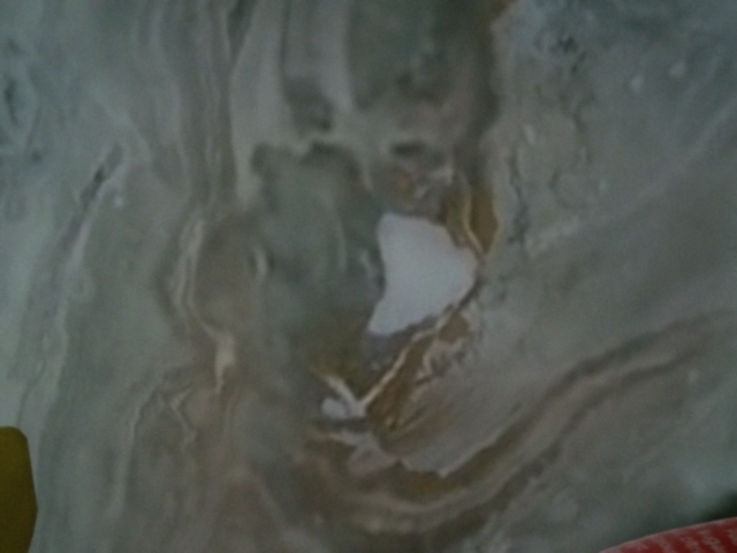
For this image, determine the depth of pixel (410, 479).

~15.7 cm

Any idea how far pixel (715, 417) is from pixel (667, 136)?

~5.3 cm

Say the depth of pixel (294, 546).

~16.1 cm

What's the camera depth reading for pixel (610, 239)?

~14.4 cm

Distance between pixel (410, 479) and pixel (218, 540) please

~3.8 cm

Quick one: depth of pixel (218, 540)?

~16.0 cm

